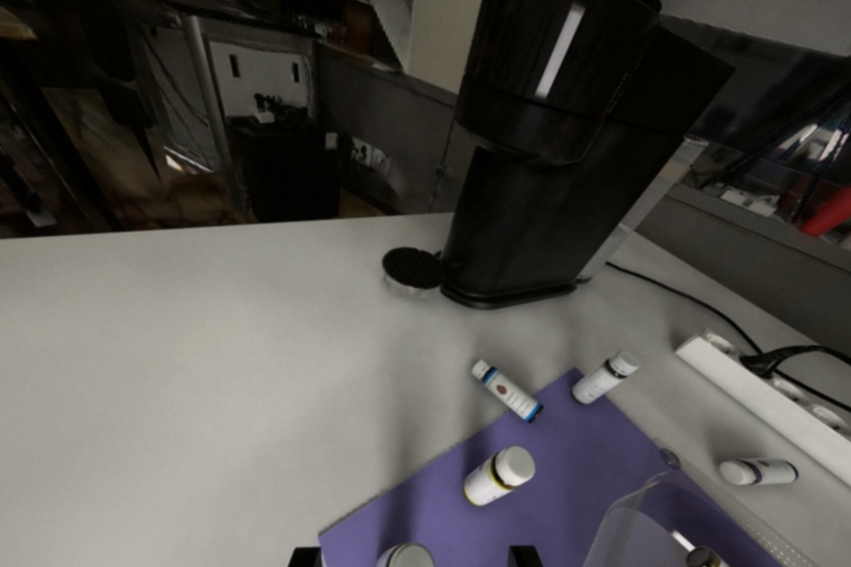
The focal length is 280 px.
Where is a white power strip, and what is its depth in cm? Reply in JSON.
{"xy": [833, 436], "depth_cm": 32.3}
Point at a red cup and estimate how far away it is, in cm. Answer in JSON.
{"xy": [839, 204], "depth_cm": 87.7}
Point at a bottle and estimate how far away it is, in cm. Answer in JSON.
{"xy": [526, 404], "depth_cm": 27.4}
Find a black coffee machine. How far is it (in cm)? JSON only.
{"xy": [531, 95], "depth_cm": 21.6}
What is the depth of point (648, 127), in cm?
28.6
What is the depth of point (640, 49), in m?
0.21
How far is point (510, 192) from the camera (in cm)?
29.1
